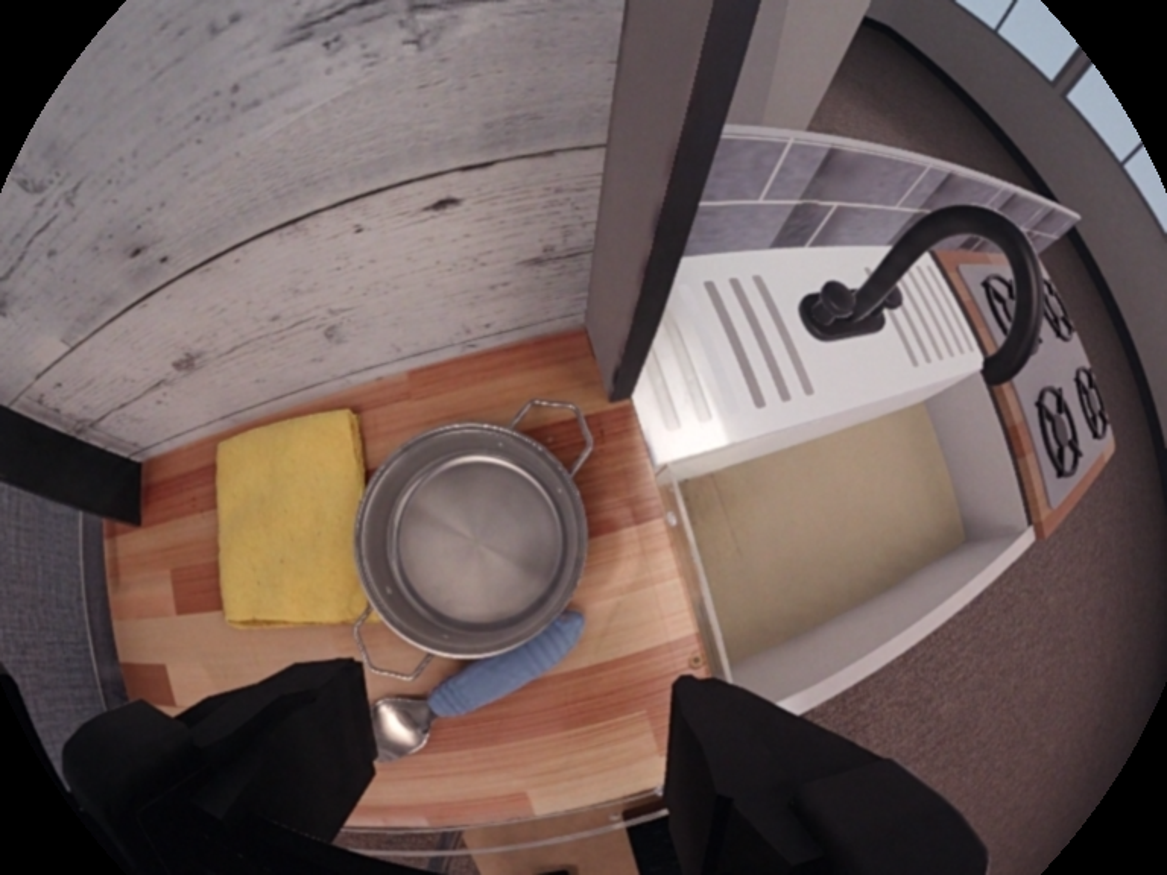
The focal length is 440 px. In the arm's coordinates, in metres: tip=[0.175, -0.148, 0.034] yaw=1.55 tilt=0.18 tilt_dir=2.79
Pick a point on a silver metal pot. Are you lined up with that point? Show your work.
Silver metal pot: at (444, 503)
Where the gripper would land: (536, 631)
Offset right in the picture ≈ -0.046 m
Offset up in the picture ≈ 0.054 m
Picture right, in the arm's axes = (cos(yaw), sin(yaw)) = (cos(1.55), sin(1.55)) = (0.021, 1.000)
Picture up, in the arm's axes = (-sin(yaw), cos(yaw)) = (-1.000, 0.021)
Move = offset right × picture right + offset up × picture up = -0.046 × (0.021, 1.000) + 0.054 × (-1.000, 0.021) = (-0.055, -0.045) m
Target = tip + move = (0.175, -0.148) + (-0.055, -0.045) = (0.120, -0.193) m
Distance to move = √((-0.055)² + (-0.045)²) = 0.071 m
Lined up (within 0.02 m)? 0.071 ≥ 0.02, so no
